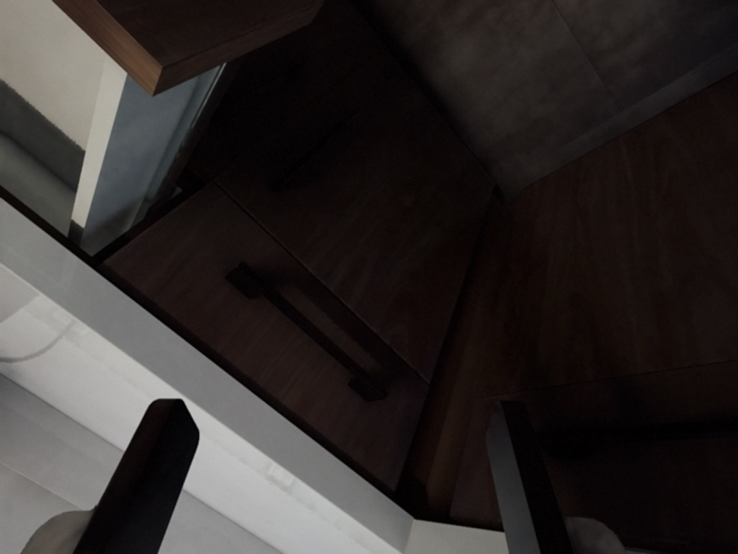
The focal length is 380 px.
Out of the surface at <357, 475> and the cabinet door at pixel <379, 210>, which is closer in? surface at <357, 475>
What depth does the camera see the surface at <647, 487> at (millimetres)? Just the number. 310
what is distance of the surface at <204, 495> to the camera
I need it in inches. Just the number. 28.6
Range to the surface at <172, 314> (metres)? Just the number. 0.355
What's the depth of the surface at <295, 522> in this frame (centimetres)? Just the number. 53.8
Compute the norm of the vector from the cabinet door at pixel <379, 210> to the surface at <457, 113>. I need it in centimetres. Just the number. 47.8
